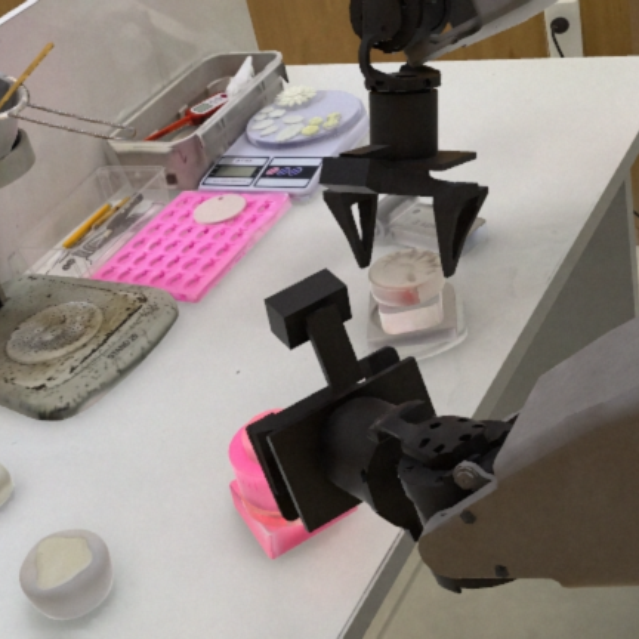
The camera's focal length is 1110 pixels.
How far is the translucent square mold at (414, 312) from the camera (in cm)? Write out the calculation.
Physical size ≈ 5.3 cm
Edge pixels: (380, 319), (442, 308)
Size in pixels = √((442 - 380)² + (319 - 308)²) = 63 px
Distance = focal length × physical size / size in pixels = 1110 × 5.3 / 63 = 93.4 cm
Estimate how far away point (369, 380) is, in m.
0.654
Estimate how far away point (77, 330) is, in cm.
111.1
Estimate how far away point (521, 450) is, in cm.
47.1
